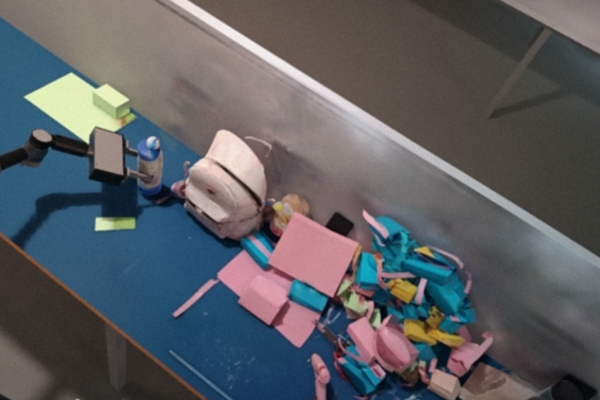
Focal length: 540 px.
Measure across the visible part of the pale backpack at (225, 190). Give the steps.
Actual size: about 30.3 cm
Edges: (186, 161), (267, 222)
Size in the image = sqrt((267 - 186)^2 + (222 - 161)^2) = 101 px
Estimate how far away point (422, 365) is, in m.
1.40
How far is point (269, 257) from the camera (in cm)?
152.6
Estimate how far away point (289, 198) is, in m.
1.56
